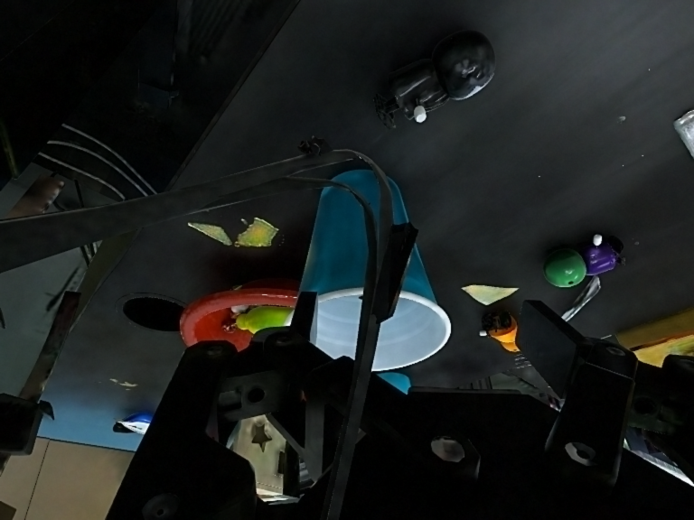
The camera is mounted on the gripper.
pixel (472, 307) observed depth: 42 centimetres
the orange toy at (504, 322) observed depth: 41 centimetres
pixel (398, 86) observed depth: 20 centimetres
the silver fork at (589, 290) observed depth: 38 centimetres
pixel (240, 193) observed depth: 7 centimetres
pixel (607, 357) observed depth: 11 centimetres
